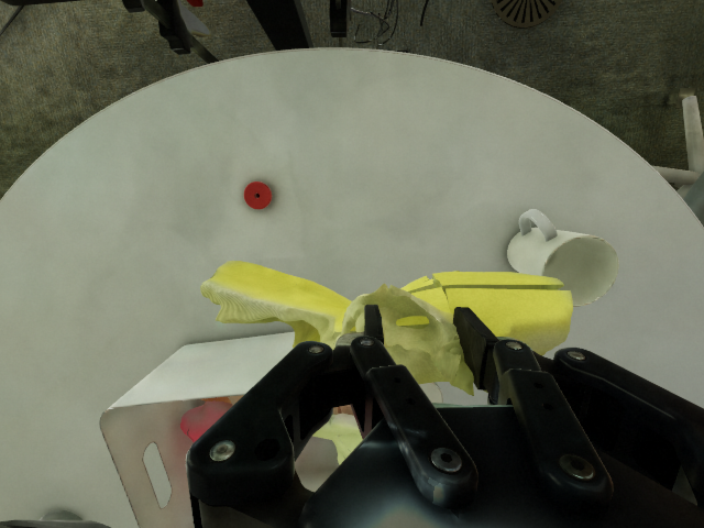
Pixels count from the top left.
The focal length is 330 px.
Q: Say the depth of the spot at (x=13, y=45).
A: That's 103.6 centimeters.
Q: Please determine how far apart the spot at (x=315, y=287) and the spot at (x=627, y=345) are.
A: Straight line: 51.0 centimeters.
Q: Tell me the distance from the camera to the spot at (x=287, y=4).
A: Somewhere near 58.0 centimeters.
